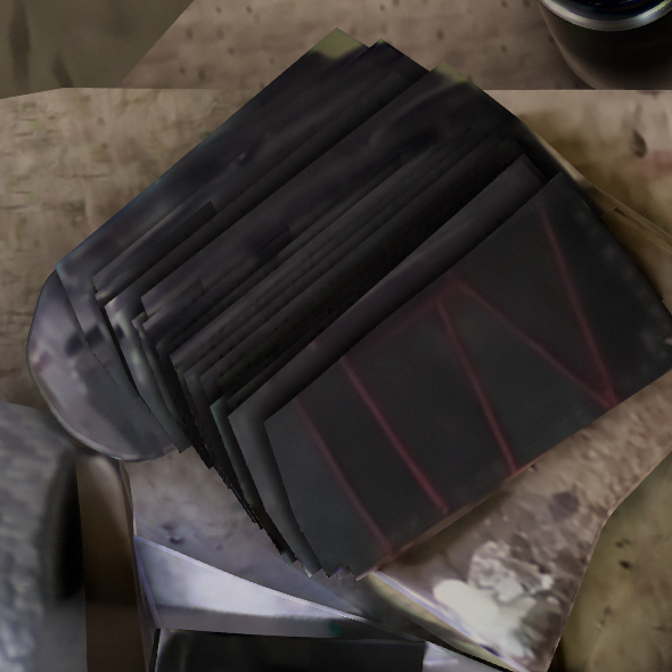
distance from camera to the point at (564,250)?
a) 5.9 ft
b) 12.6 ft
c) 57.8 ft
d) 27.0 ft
a

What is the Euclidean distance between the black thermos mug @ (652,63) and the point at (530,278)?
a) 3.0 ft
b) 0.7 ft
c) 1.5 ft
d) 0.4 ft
b

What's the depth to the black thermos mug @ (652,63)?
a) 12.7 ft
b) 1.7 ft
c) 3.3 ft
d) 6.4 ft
d

